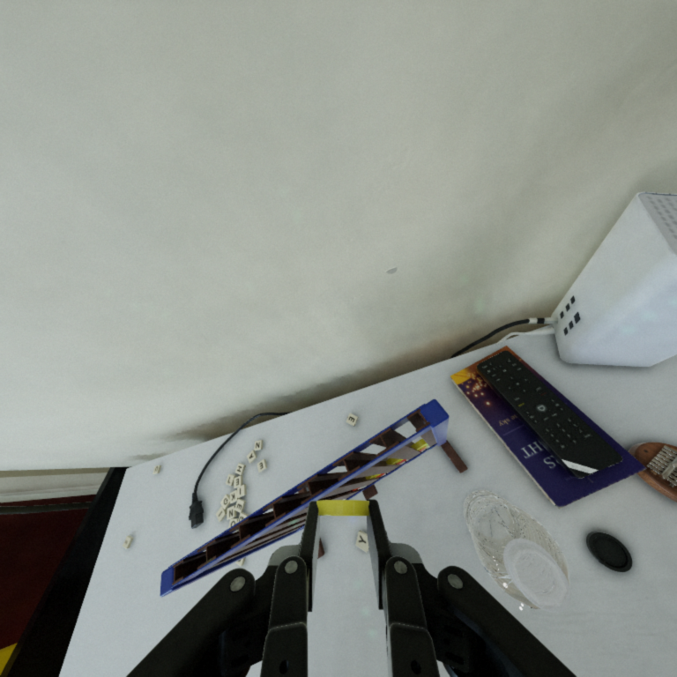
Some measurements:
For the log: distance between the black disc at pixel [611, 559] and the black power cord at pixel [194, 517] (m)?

~0.651 metres

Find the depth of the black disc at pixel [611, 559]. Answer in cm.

~23.4 centimetres

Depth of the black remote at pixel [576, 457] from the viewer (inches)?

~9.7 inches

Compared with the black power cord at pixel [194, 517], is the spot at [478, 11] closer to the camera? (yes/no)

Yes

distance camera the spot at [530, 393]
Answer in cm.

~29.0 centimetres

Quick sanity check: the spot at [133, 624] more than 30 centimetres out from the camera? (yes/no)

Yes

